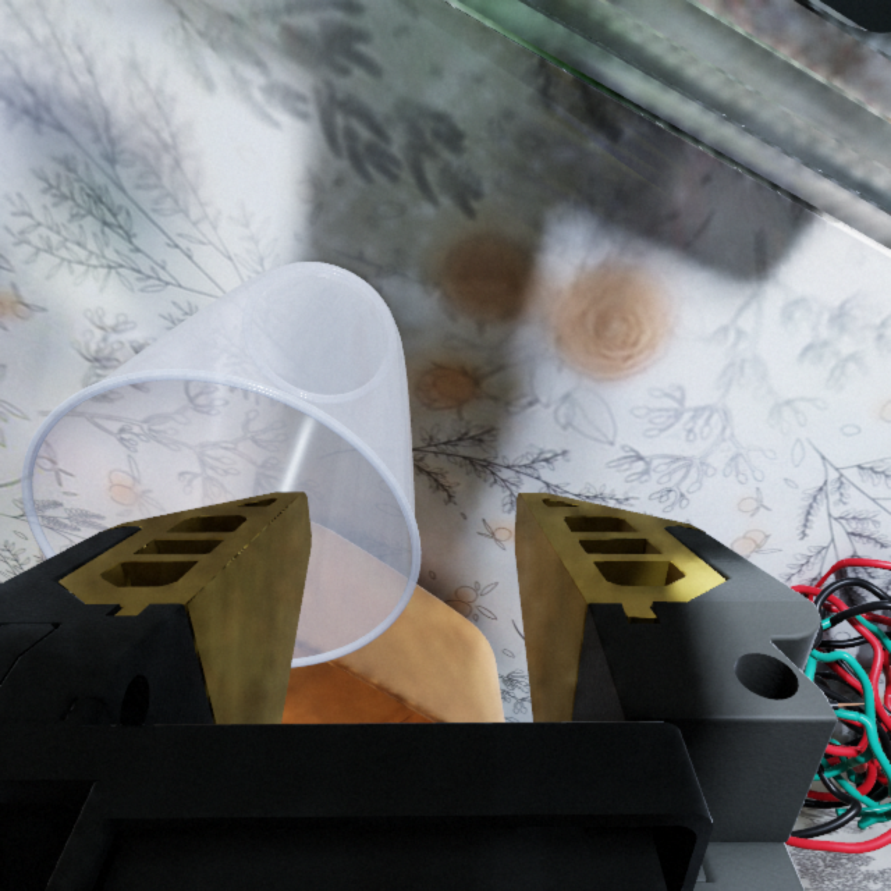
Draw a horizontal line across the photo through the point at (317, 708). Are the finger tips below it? no
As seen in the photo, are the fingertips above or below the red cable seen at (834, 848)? above
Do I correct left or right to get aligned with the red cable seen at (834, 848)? right
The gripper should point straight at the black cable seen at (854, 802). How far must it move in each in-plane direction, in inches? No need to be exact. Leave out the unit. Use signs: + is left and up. -6, -6
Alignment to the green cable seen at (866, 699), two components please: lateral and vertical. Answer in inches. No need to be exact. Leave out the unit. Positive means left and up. -6, -4
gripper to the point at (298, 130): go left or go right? left
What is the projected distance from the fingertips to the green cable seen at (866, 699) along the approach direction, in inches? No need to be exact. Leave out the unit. 2
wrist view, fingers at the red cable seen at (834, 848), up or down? down
